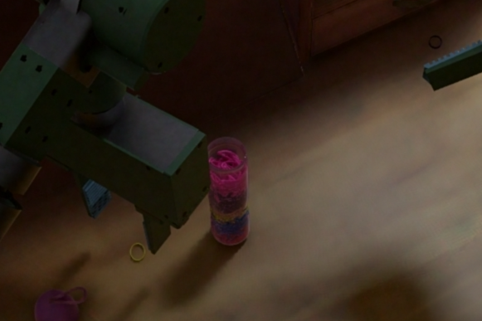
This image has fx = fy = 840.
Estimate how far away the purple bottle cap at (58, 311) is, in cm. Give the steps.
Physical span ≈ 3.7 cm
Opposite edges: (35, 311), (78, 311)
Apparent span = 78 - 35 = 43 px
Distance from the camera = focal length × physical span / apparent span = 840 × 3.7 / 43 = 72.3 cm
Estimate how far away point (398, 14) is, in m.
0.92
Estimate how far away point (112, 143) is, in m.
0.58
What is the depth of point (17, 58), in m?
0.46
